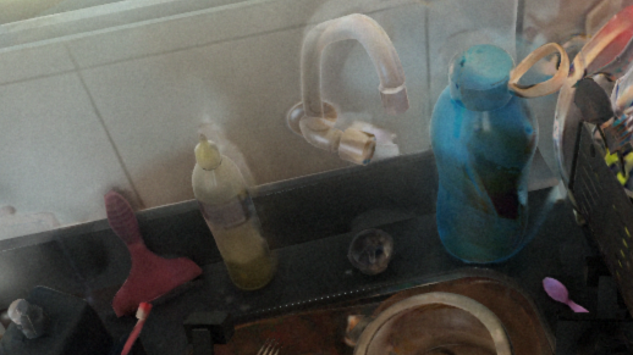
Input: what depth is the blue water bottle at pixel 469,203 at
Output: 94.2 centimetres.
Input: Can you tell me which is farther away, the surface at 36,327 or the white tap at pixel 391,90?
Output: The surface at 36,327.
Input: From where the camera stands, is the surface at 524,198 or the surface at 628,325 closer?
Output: The surface at 628,325.
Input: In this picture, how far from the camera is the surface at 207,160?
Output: 89.6 centimetres.
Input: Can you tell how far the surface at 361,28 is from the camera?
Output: 71.5 centimetres.
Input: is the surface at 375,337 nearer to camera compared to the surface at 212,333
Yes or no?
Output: No.
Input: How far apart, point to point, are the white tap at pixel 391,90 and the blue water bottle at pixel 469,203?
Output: 28.9 centimetres.
